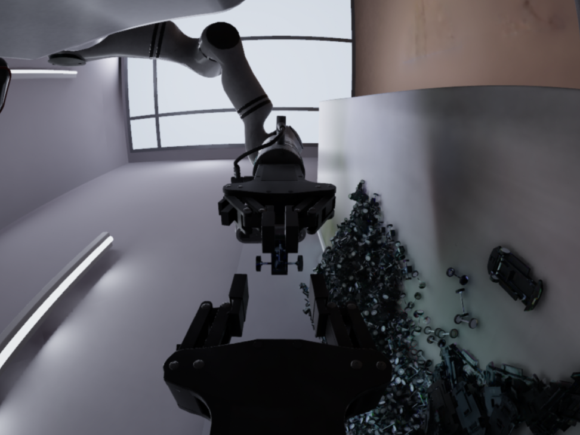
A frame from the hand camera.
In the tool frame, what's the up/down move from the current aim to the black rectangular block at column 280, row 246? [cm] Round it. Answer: 2 centimeters up.
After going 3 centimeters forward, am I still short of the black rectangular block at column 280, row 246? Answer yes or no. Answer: No.
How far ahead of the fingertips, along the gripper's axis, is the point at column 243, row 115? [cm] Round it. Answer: 33 centimeters.
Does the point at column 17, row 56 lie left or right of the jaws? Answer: Left.
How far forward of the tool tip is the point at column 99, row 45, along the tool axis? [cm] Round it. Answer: 25 centimeters.
